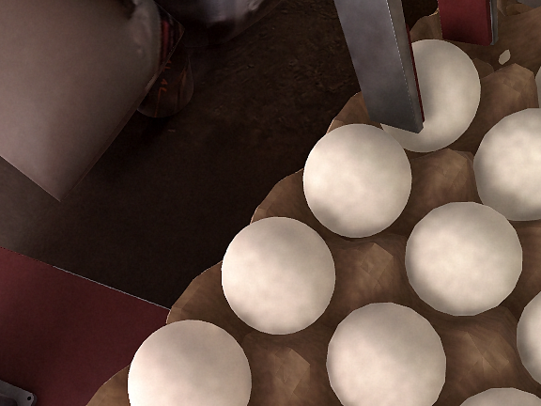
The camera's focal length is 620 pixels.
depth from camera for the egg at (341,180)

22.3 centimeters

i need the depth for point (169,47)

134.5 centimeters

What's the camera's distance to point (247,78)?

158.2 centimeters

I need to know which is nearer the camera, point (492,315) or point (1,343).

Point (492,315)

how far point (492,315) from the egg at (341,180)

7.9 centimeters

